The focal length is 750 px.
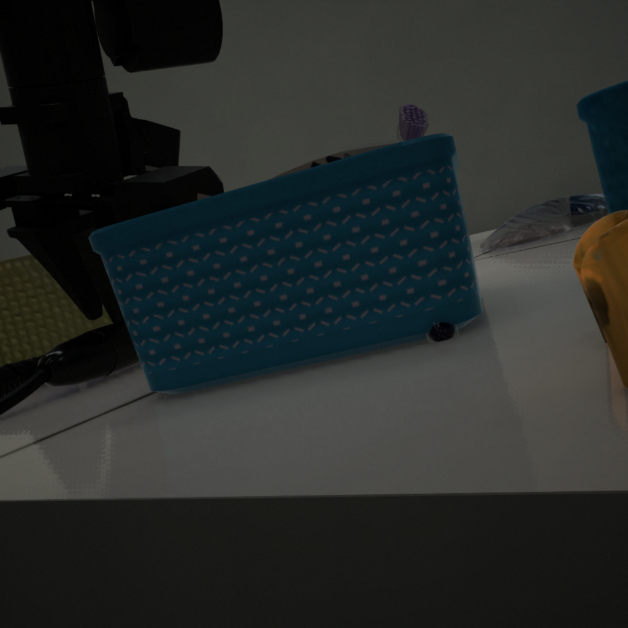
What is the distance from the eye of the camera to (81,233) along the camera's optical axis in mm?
457

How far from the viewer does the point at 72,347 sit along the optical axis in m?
0.397

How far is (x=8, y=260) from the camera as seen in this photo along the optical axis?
0.534 metres

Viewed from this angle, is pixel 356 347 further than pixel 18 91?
No

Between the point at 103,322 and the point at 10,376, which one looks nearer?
the point at 10,376

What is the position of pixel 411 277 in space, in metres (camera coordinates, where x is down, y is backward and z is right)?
(-0.013, -0.260, 0.034)

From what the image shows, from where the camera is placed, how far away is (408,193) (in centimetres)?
25.5

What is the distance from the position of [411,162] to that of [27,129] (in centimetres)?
28.4

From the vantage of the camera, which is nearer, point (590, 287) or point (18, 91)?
point (590, 287)

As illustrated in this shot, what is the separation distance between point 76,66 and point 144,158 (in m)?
0.078

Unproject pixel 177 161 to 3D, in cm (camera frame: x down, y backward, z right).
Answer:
(-10.6, -52.5, -9.5)

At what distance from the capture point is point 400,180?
0.255 metres

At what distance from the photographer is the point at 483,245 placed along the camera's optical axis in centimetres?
66.9

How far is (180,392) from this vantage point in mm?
291

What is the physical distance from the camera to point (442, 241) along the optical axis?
0.850 feet

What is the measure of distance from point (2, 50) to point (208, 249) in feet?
0.820

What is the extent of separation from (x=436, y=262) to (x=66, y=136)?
0.275m
